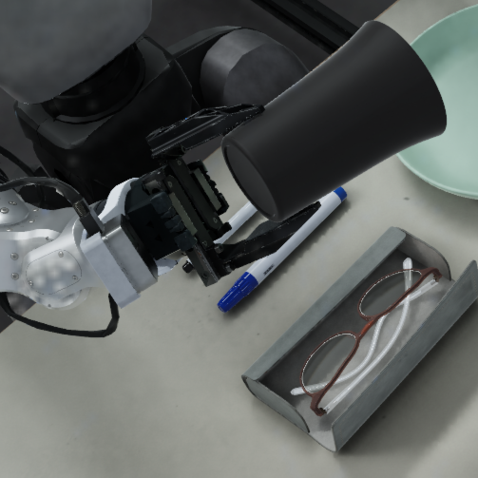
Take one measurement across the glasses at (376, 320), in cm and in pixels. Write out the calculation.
Actual size ≈ 11.9 cm
Opposite edges: (310, 396), (421, 270)
Size in the image = sqrt((421 - 310)^2 + (396 - 270)^2) = 168 px
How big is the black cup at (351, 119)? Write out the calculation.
Actual size ≈ 13.6 cm
Opposite edges: (249, 202), (423, 62)
Size in the image = sqrt((423 - 249)^2 + (202 - 62)^2) = 223 px
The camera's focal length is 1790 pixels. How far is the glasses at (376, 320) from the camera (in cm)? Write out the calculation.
Distance from the camera = focal length * actual size / size in the image = 1790 * 11.9 / 168 = 126.8 cm
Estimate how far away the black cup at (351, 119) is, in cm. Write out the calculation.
Distance from the camera = focal length * actual size / size in the image = 1790 * 13.6 / 223 = 109.2 cm
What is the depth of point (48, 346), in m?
1.300
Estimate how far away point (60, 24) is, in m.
1.379
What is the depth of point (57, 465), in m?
1.235
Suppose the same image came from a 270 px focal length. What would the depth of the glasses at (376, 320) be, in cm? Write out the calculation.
Distance from the camera = focal length * actual size / size in the image = 270 * 11.9 / 168 = 19.1 cm
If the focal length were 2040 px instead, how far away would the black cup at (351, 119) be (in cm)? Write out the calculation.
Distance from the camera = focal length * actual size / size in the image = 2040 * 13.6 / 223 = 124.4 cm
